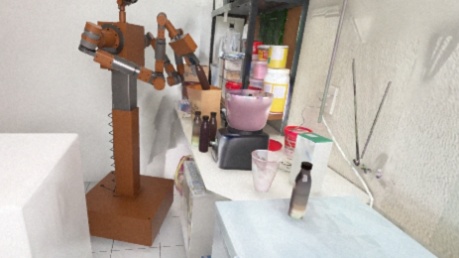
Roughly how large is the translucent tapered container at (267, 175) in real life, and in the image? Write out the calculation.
True span ≈ 15.1 cm
Edge pixels: (266, 149), (266, 191)
Span in the image = 191 - 149 = 42 px
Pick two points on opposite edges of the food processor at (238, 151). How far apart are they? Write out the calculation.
True span ≈ 16.7 cm
Edge pixels: (237, 169), (241, 130)
Span in the image = √((241 - 237)² + (169 - 130)²) = 39 px
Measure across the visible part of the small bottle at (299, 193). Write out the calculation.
True span ≈ 15.6 cm
Edge pixels: (294, 219), (305, 170)
Span in the image = √((305 - 294)² + (219 - 170)²) = 50 px
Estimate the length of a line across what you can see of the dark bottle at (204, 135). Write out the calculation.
True span ≈ 15.9 cm
Edge pixels: (203, 152), (205, 120)
Span in the image = √((205 - 203)² + (152 - 120)²) = 32 px
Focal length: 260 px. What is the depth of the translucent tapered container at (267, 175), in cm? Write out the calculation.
Distance from the camera = focal length · true span / span in the image = 260 · 15.1 / 42 = 93.5 cm
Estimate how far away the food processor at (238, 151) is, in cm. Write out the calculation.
Distance from the camera = focal length · true span / span in the image = 260 · 16.7 / 39 = 111.3 cm
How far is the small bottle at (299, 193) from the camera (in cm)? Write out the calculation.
Distance from the camera = focal length · true span / span in the image = 260 · 15.6 / 50 = 81.1 cm
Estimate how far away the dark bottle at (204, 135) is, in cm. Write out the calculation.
Distance from the camera = focal length · true span / span in the image = 260 · 15.9 / 32 = 129.2 cm
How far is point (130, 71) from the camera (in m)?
1.346
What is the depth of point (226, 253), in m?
0.737
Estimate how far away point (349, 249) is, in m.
0.688
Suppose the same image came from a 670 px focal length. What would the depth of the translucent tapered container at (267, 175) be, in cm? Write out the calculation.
Distance from the camera = focal length · true span / span in the image = 670 · 15.1 / 42 = 240.9 cm
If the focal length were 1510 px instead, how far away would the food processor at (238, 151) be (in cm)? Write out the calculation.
Distance from the camera = focal length · true span / span in the image = 1510 · 16.7 / 39 = 646.6 cm
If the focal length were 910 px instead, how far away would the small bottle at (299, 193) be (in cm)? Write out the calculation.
Distance from the camera = focal length · true span / span in the image = 910 · 15.6 / 50 = 283.9 cm
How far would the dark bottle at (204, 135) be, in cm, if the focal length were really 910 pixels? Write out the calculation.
Distance from the camera = focal length · true span / span in the image = 910 · 15.9 / 32 = 452.2 cm
